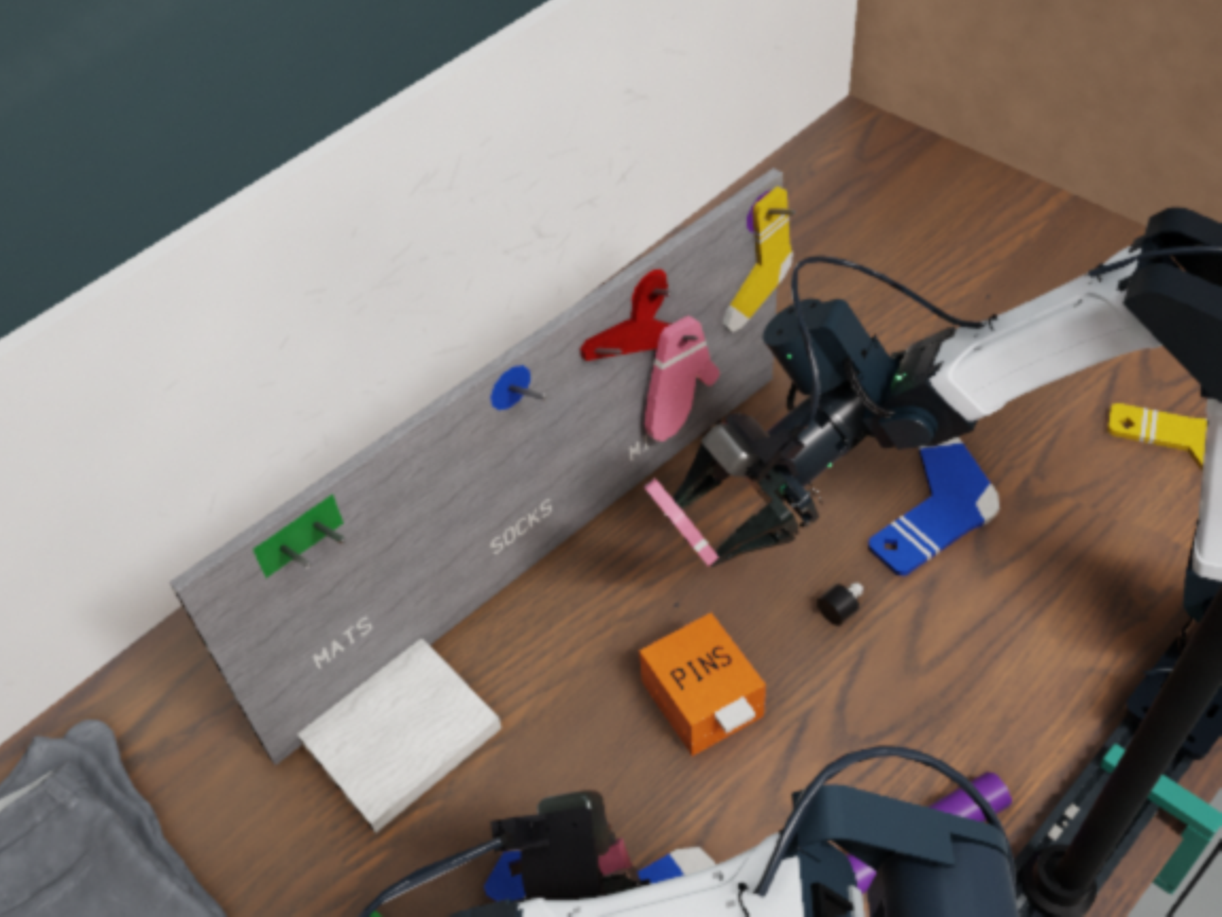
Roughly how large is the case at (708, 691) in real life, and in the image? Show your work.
Physical span ≈ 10.6 cm
Opposite edges: (670, 633), (736, 732)
Span in pixels = √((736 - 670)² + (732 - 633)²) = 119 px
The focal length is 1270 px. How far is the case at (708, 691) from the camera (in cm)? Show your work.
Distance = focal length × physical span / span in pixels = 1270 × 10.6 / 119 = 113.1 cm
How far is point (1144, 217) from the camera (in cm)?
150.6
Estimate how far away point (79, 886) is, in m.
1.07
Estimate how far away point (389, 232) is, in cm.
123.1
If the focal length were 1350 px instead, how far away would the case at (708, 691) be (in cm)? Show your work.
Distance = focal length × physical span / span in pixels = 1350 × 10.6 / 119 = 120.3 cm
